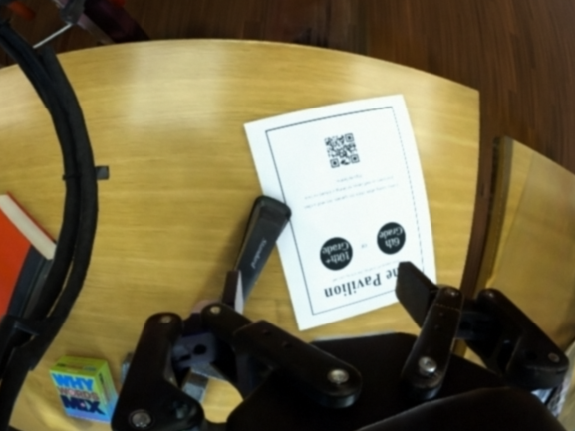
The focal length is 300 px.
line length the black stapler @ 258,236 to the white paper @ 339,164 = 141 mm
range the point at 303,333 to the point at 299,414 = 355 mm
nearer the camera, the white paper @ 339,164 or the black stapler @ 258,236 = the black stapler
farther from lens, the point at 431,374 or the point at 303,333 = the point at 303,333
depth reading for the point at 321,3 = 1057 mm
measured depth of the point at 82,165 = 73 mm
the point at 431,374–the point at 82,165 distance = 113 mm
